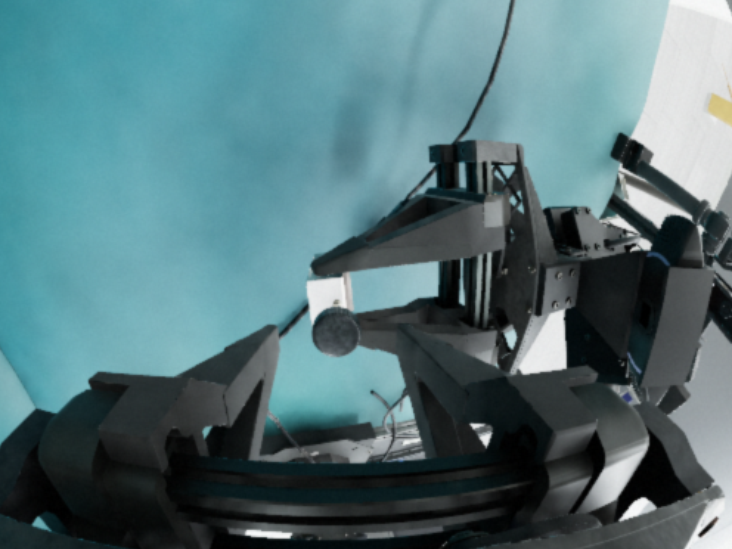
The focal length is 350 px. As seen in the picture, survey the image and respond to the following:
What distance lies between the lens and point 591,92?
0.865 feet

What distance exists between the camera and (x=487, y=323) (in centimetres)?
18.2

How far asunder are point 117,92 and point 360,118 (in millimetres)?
161

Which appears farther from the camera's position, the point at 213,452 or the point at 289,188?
the point at 289,188

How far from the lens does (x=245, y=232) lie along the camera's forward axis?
247 millimetres

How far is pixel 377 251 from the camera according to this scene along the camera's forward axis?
158 millimetres

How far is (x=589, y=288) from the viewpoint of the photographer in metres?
0.164

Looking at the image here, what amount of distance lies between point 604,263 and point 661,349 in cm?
5.5

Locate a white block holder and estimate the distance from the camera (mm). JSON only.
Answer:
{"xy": [331, 322], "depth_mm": 127}

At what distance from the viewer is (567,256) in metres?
0.176

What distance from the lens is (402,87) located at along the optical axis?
21.7 cm

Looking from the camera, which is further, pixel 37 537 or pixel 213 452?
pixel 213 452

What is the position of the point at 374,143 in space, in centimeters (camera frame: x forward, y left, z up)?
(23.8, -0.7, 9.4)

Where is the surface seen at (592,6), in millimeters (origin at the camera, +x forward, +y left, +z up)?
(204, -214, 244)

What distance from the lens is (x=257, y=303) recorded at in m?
0.294

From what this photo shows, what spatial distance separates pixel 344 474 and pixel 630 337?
0.529ft

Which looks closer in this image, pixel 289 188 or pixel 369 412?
pixel 289 188

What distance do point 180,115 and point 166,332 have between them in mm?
196
